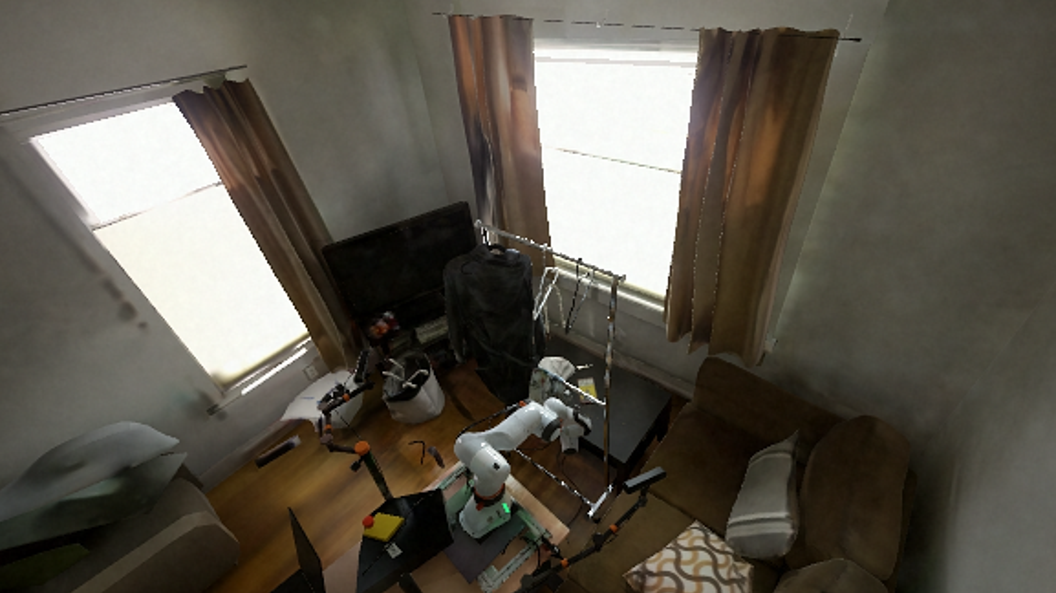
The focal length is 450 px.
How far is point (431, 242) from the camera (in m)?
3.099
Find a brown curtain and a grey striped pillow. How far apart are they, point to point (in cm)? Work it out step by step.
Brown curtain: at (778, 85), depth ≈ 168.2 cm
Grey striped pillow: at (764, 518), depth ≈ 193.8 cm
Gap across the image ≈ 175.7 cm
Depth gap = 193.8 − 168.2 = 25.6 cm
Distance = √(gap across the image² + depth gap²) = √(175.7² + 25.6²) = 177.6 cm
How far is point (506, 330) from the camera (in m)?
2.230
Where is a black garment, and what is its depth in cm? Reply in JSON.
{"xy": [498, 282], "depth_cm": 213.8}
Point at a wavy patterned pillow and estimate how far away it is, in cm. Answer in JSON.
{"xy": [685, 573], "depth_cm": 181.1}
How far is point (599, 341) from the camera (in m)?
3.502
